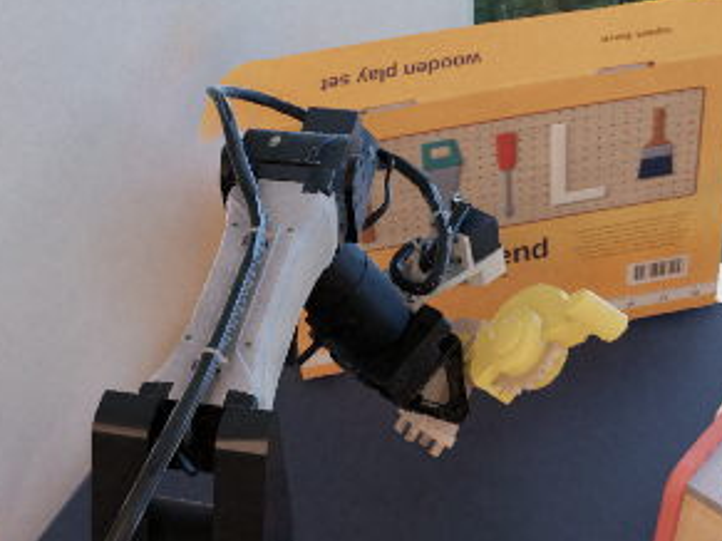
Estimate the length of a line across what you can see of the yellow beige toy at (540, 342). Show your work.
Physical span: about 6.8 cm
Edges: (519, 292), (555, 377)
Span in pixels = sqrt((555 - 519)^2 + (377 - 292)^2) = 92 px
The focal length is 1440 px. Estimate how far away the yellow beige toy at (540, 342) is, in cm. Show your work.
Depth = focal length * physical span / span in pixels = 1440 * 6.8 / 92 = 106.4 cm
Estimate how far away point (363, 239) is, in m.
1.20
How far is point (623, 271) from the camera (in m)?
1.27
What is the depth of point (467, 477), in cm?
120.4
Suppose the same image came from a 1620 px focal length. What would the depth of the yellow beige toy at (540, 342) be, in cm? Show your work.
Depth = focal length * physical span / span in pixels = 1620 * 6.8 / 92 = 119.7 cm
